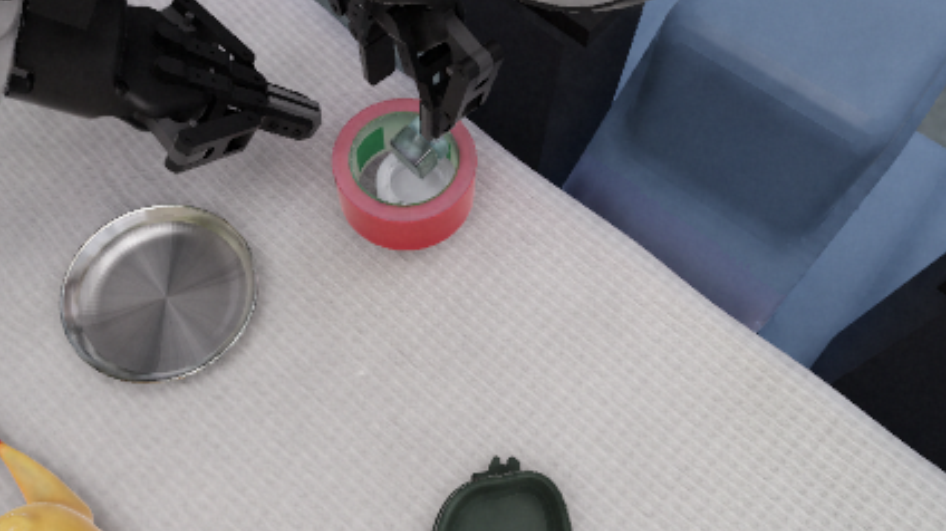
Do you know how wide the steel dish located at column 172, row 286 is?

About 14 centimeters, judging by the image.

